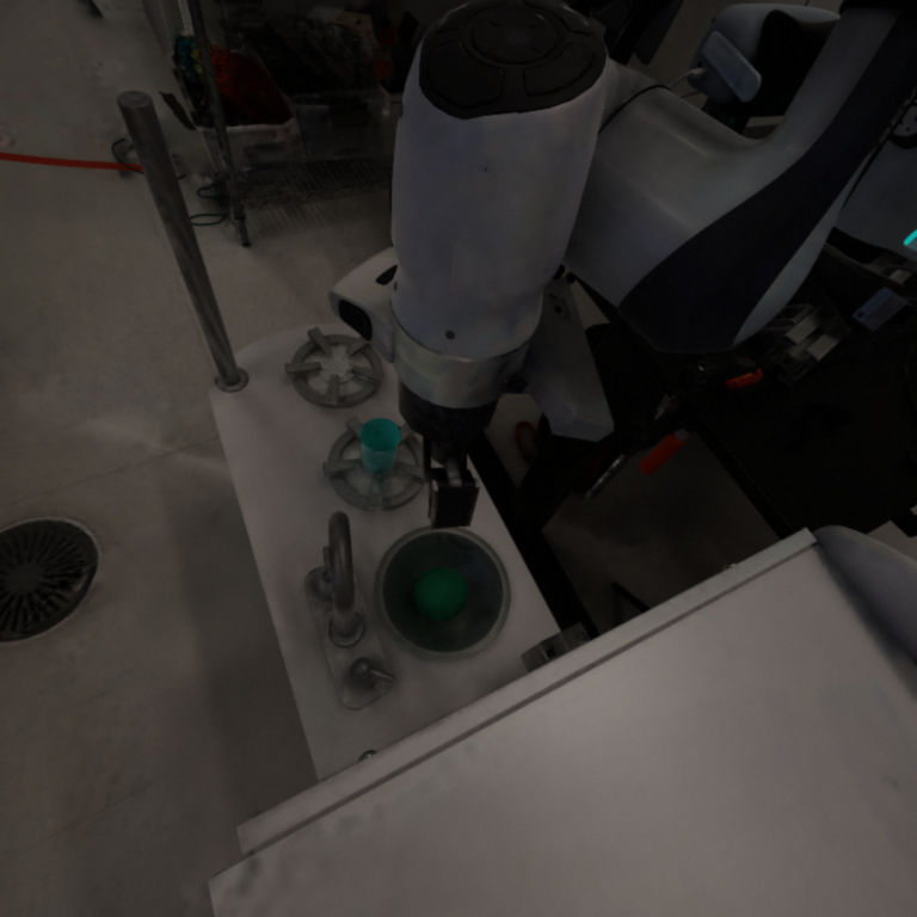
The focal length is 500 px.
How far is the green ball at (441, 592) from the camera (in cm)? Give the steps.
Physical span ≈ 6.5 cm
Edge pixels: (441, 567), (441, 622)
Apparent span = 622 - 567 = 55 px
Depth = focal length * physical span / apparent span = 500 * 6.5 / 55 = 59.1 cm
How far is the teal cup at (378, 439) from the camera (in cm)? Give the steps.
Physical span ≈ 7.2 cm
Edge pixels: (370, 472), (384, 419)
Apparent span = sqrt((384 - 370)^2 + (472 - 419)^2) = 55 px
Depth = focal length * physical span / apparent span = 500 * 7.2 / 55 = 65.5 cm
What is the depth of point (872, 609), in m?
0.249
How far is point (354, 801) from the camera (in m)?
0.177
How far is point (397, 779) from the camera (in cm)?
18.2
